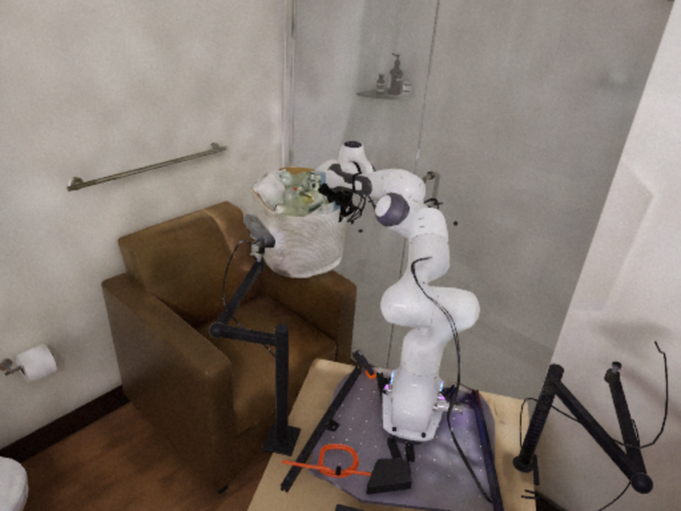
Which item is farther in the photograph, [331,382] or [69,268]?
[69,268]

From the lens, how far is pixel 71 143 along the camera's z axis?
189.7 cm

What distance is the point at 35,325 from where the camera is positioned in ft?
6.78

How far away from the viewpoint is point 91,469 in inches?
88.56

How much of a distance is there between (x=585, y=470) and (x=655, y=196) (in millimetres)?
1043

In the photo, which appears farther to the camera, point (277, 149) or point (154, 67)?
point (277, 149)

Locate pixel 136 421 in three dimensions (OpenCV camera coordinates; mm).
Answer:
(-936, 759, 2478)

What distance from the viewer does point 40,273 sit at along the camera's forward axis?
78.76 inches

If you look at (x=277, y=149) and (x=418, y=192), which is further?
(x=277, y=149)

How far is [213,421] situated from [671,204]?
158.6 centimetres

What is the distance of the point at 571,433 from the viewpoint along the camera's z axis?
193.2 centimetres

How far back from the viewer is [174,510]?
211.6 cm

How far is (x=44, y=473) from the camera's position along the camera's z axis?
2220mm

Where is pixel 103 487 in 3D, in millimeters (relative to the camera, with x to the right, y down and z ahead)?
(-958, 936, 2180)

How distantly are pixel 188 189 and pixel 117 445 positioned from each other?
45.53 inches

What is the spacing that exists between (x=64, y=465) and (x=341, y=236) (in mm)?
1500

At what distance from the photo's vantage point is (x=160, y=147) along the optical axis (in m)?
2.17
